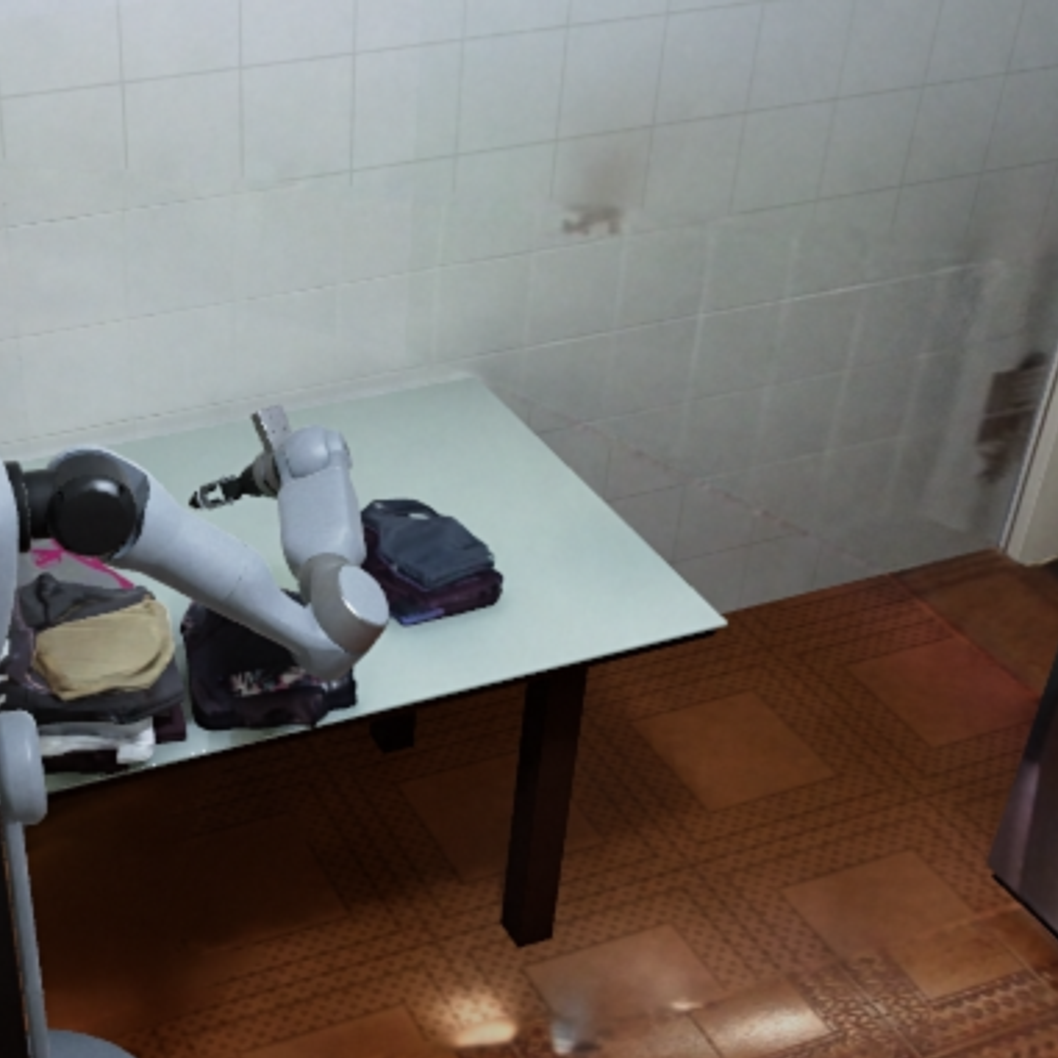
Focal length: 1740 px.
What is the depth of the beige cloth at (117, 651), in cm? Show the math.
Actual size: about 20.4 cm
Edges: (36, 674), (174, 636)
Apparent size = sqrt((174 - 36)^2 + (674 - 636)^2) = 143 px
Distance = focal length * actual size / apparent size = 1740 * 20.4 / 143 = 248.2 cm
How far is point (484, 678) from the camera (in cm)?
257.3
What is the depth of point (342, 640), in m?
2.06
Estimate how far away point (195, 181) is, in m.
2.90
